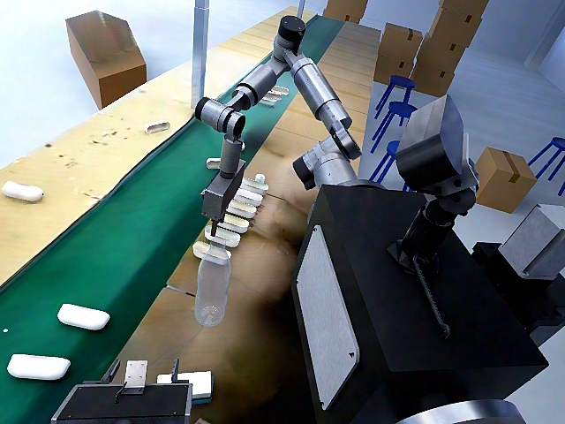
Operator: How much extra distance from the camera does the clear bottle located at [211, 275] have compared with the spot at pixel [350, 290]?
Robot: about 33.4 cm
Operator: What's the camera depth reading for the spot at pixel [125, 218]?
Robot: about 112.3 cm
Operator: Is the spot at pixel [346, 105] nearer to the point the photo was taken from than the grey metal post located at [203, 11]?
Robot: no
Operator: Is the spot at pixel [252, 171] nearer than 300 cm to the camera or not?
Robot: yes
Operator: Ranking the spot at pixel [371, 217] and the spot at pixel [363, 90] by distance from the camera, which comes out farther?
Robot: the spot at pixel [363, 90]
